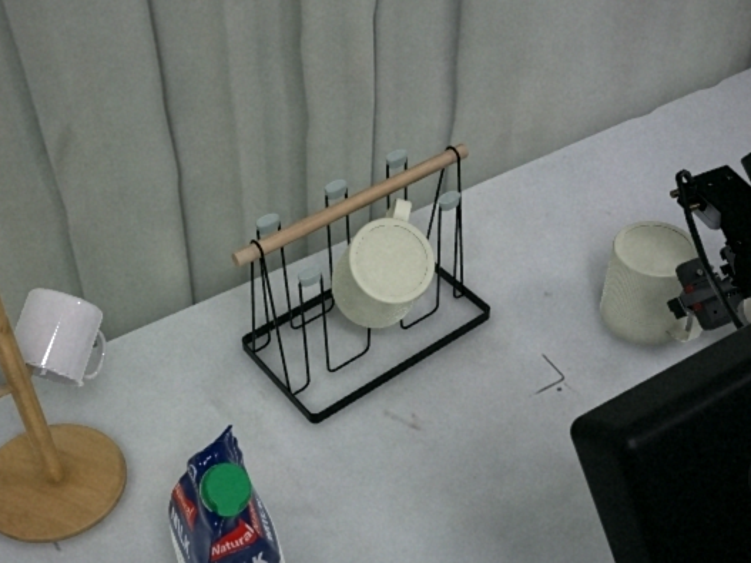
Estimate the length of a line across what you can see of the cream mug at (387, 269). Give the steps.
Physical size ≈ 8.1 cm
Opposite edges: (354, 236), (418, 299)
Size in pixels = √((418 - 354)² + (299 - 236)²) = 90 px
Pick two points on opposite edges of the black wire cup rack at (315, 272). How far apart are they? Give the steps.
Physical size ≈ 25.1 cm
Opposite edges: (242, 344), (461, 234)
Size in pixels = √((461 - 242)² + (344 - 234)²) = 245 px
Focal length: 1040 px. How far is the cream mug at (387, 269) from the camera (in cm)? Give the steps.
Depth = focal length · physical size / size in pixels = 1040 · 8.1 / 90 = 93.6 cm
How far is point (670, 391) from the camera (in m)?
0.504
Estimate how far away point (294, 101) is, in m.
1.049
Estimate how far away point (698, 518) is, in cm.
48.8
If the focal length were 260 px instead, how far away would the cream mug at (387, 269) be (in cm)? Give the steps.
Depth = focal length · physical size / size in pixels = 260 · 8.1 / 90 = 23.4 cm
